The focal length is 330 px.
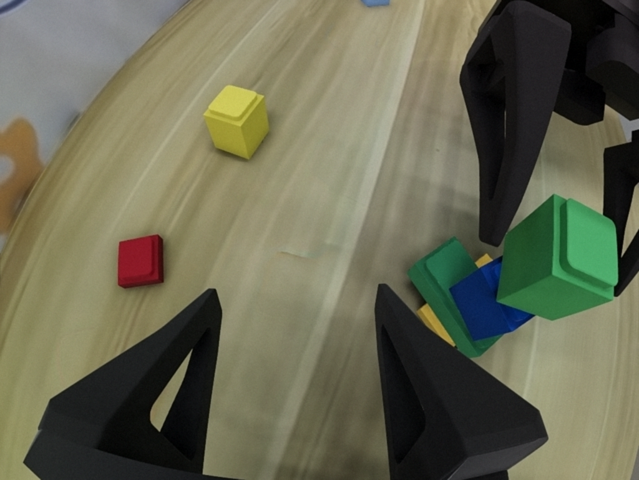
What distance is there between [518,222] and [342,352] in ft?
0.55

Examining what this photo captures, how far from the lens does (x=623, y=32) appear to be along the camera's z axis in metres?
0.06

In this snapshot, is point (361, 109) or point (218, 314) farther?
point (361, 109)

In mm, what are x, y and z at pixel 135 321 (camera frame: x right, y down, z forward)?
(-122, 54, 192)

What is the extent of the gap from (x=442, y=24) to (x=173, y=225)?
375mm

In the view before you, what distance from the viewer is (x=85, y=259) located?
20.7 cm

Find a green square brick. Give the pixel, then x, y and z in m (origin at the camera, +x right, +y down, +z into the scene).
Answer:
[566, 248], at (0.078, 0.003, 0.085)

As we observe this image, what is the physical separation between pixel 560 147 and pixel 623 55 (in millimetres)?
243

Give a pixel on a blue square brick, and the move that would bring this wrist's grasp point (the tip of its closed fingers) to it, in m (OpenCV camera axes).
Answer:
[477,320], offset (0.086, 0.017, 0.023)

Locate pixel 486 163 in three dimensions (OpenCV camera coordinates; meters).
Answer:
(0.063, -0.029, 0.112)

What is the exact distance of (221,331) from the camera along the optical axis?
0.19m

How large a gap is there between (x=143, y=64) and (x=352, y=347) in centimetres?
34.4

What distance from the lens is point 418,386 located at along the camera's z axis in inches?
2.78

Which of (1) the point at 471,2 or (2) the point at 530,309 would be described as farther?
(1) the point at 471,2

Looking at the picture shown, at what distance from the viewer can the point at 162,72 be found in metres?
0.28

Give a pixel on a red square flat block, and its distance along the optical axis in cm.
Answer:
[133,271], 19.0 cm

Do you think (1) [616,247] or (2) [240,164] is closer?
(1) [616,247]

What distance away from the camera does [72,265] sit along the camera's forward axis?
0.671ft

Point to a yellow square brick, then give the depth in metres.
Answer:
(239, 109), 0.204 metres

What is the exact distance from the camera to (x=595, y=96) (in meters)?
0.10

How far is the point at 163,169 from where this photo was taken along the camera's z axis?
0.24m
